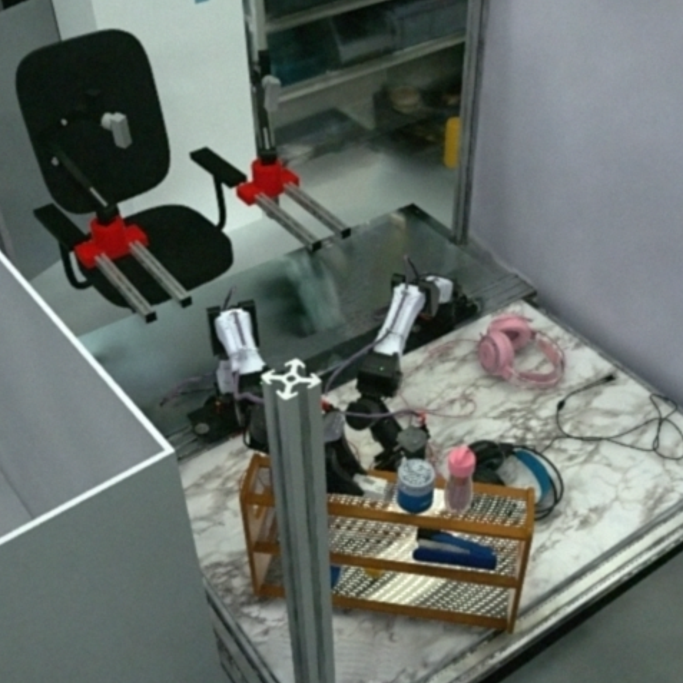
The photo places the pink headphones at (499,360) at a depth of 2.1 metres.
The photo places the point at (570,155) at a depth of 2.1 metres.
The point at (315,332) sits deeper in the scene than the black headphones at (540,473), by 0.4 metres.
